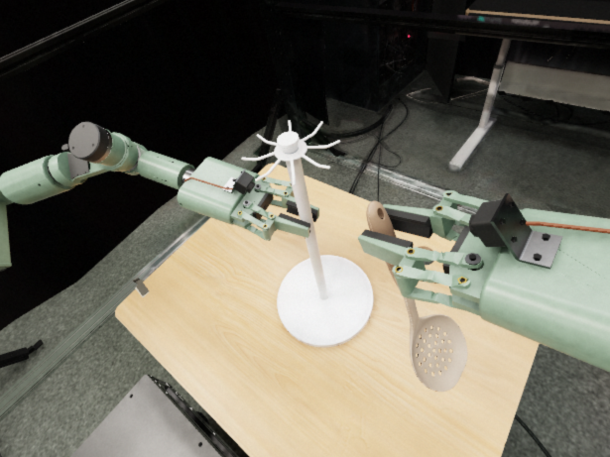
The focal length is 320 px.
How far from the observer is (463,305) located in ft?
0.747

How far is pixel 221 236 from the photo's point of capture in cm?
85.3

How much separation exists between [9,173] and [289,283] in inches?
21.14

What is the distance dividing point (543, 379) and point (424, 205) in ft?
2.702

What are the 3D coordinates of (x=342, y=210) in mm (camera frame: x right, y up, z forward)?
(100, 47, 833)

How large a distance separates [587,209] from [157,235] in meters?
2.105

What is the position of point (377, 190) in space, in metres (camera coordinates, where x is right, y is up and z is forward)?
(0.385, 0.200, 1.666)

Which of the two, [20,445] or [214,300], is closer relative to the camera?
[214,300]

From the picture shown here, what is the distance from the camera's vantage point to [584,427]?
949 mm

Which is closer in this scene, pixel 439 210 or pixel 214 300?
pixel 439 210

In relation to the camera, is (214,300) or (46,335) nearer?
(214,300)

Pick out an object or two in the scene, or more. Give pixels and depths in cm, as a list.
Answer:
- brown slotted skimmer spoon (420, 322): 42.6 cm
- white utensil stand (322, 304): 67.1 cm

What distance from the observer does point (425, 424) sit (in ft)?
1.722

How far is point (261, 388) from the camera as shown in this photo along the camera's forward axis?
1.985 feet

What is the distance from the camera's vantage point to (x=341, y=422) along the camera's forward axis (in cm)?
54.8

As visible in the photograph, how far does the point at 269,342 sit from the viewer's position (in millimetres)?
655

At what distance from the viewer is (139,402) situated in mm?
865

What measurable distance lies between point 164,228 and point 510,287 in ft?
5.983
